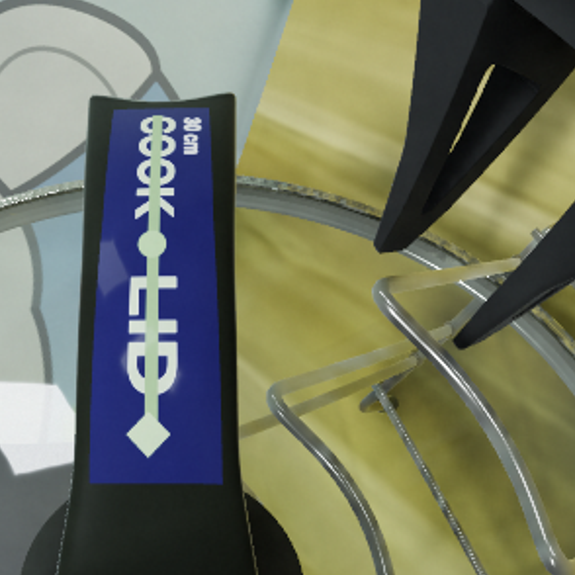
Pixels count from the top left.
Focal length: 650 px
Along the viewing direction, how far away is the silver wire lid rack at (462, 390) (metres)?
Estimated at 0.14m.

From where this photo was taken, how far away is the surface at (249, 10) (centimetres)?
Roughly 36cm.

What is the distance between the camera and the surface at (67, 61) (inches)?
Roughly 12in from the viewpoint.

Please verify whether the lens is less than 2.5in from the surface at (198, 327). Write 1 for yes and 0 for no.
0

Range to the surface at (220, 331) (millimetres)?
It's 123mm away.

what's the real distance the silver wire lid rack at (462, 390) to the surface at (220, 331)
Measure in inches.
Roughly 2in.

